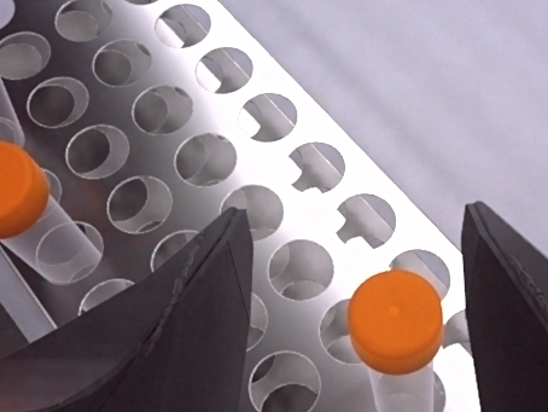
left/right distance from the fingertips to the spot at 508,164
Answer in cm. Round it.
6 centimeters right or so.
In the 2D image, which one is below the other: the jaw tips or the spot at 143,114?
In the 2D image, the jaw tips are below the spot at 143,114.
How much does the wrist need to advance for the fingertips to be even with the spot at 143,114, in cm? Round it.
Roughly 15 centimeters ahead of the tips.
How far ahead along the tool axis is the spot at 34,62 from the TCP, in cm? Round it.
It's 17 centimeters.
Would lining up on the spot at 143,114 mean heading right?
no
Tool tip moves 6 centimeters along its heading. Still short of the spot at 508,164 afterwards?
yes
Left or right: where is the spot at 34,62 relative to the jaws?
The answer is left.
